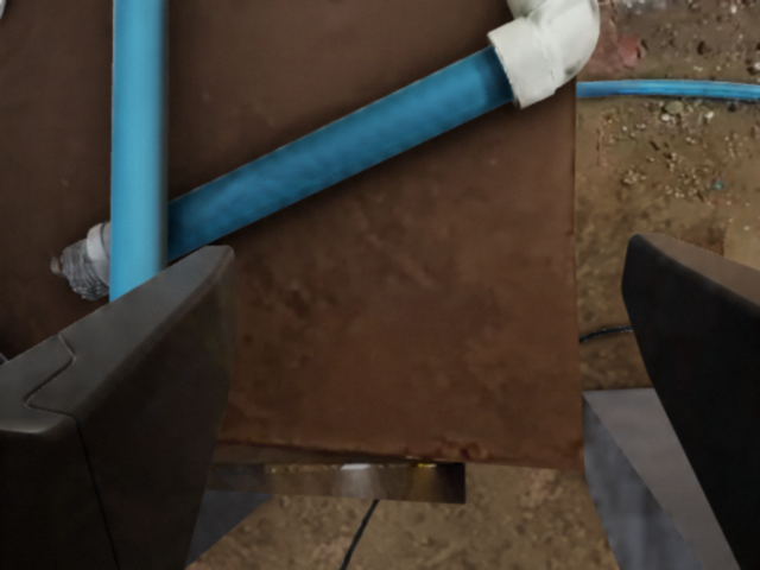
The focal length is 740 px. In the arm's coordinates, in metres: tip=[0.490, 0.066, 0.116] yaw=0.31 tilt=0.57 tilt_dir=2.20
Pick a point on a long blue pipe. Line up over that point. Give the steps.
Long blue pipe: at (146, 99)
Where the gripper would land: (480, 285)
Error right in the image ~ -0.120 m
Error up in the image ~ 0.072 m
Image right, in the arm's axes = (cos(yaw), sin(yaw)) = (cos(0.31), sin(0.31)) = (0.952, 0.305)
Image up, in the arm's axes = (-sin(yaw), cos(yaw)) = (-0.305, 0.952)
Move = error right * image right + error up * image up = -0.120 * (0.952, 0.305) + 0.072 * (-0.305, 0.952) = (-0.136, 0.032) m
New position = tip + move = (0.490, 0.066) + (-0.136, 0.032) = (0.354, 0.098) m
Distance to move = sqrt((-0.136)**2 + 0.032**2) = 0.140 m
Already lined up (within 0.02 m)? 0.140 >= 0.02, so no
